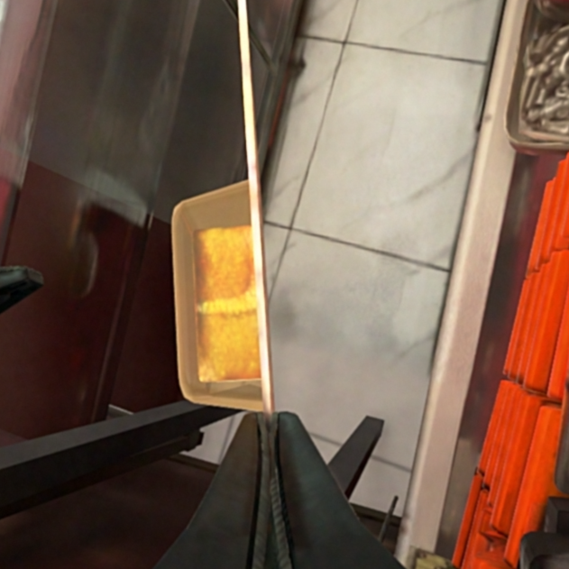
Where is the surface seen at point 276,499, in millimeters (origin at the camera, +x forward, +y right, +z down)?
(69, -1, 26)

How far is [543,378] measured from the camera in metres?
0.278

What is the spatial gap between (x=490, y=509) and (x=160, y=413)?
2.218ft

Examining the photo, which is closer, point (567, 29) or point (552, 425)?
point (552, 425)

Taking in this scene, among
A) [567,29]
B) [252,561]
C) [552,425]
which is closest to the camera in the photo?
[252,561]

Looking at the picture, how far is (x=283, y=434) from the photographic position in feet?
0.288

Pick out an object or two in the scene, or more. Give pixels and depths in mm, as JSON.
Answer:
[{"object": "orange box", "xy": [553, 279], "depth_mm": 284}]

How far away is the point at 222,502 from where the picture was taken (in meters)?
0.068

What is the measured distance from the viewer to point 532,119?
44.1 cm

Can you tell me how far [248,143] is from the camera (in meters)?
0.104

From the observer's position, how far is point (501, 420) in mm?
366

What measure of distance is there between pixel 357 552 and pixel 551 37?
0.460 meters

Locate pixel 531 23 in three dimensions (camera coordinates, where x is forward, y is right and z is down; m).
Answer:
(0.460, 0.184, -0.193)

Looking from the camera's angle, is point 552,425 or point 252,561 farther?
point 552,425

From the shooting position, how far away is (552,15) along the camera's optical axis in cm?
45.1

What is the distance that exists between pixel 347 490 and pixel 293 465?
74.3 centimetres

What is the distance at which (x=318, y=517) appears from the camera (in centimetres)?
6.4
